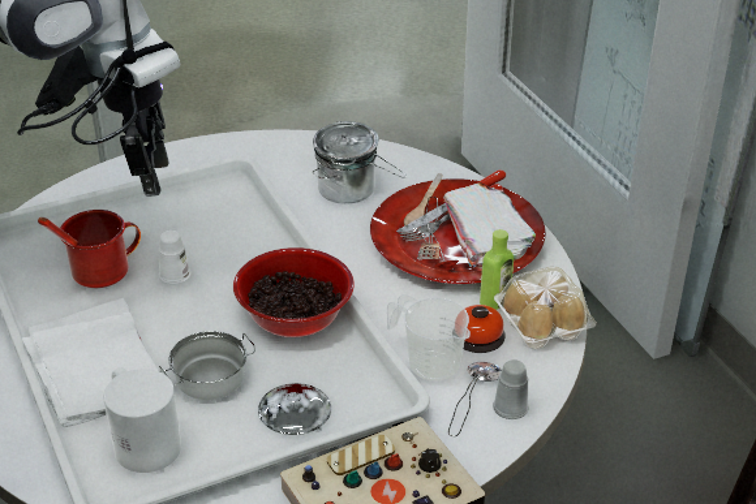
**Do you know how wide the white mug at <155, 435> is, in centimetres? Answer in a sentence.**
The span of the white mug at <155, 435> from edge to edge is 8 cm.

**Need the farther of the white container at <171, 265> and the white mug at <155, 435> from the camera. Answer in a sentence.**
Seen from the camera, of the white container at <171, 265> and the white mug at <155, 435> the further one is the white container.

**Measure the white mug at <155, 435> for me, longest side. Use centimetres. Answer in a sentence.**
Judging from the image, the white mug at <155, 435> is about 12 cm long.

**Let me know the depth of the wooden busy board at <383, 502>. Use centimetres. Answer in a sentence.**
The estimated depth of the wooden busy board at <383, 502> from the camera is 145 cm.

